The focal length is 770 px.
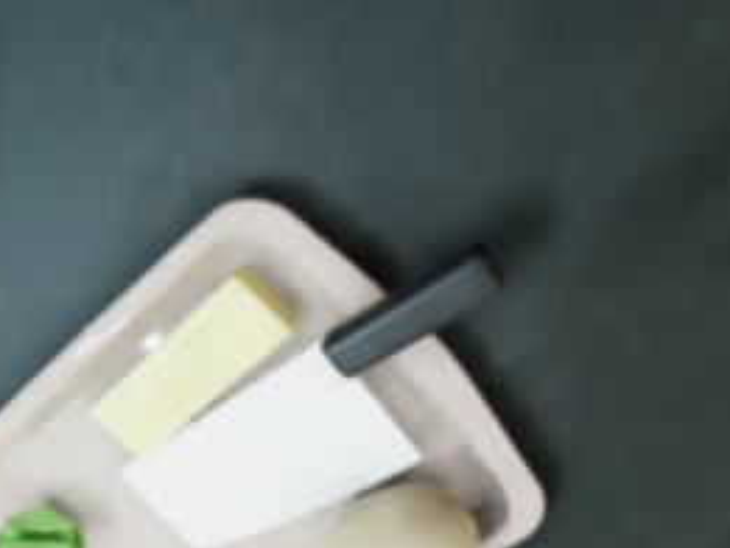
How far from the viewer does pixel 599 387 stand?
247 mm

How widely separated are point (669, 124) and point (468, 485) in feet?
0.418

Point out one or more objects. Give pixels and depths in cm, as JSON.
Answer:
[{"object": "toy cleaver", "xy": [289, 462], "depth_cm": 25.4}]

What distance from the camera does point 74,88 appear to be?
22.9cm

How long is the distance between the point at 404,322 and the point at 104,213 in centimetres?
10.0

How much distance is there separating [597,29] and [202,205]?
118mm

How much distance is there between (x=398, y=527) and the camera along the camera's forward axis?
0.759 feet

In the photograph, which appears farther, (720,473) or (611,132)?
(720,473)

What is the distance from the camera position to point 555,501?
264 mm

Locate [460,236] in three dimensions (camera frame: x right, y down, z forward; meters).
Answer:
(0.027, -0.010, 0.234)

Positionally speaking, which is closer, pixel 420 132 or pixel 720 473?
pixel 420 132

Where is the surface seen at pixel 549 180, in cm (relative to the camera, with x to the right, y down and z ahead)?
(5.1, -2.4, 22.6)

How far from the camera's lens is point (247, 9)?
218 millimetres

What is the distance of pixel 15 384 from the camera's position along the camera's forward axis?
26.9 cm

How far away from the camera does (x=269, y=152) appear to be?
0.756 ft

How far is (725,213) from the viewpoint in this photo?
0.224 meters

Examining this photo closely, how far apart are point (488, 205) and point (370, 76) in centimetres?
4.8
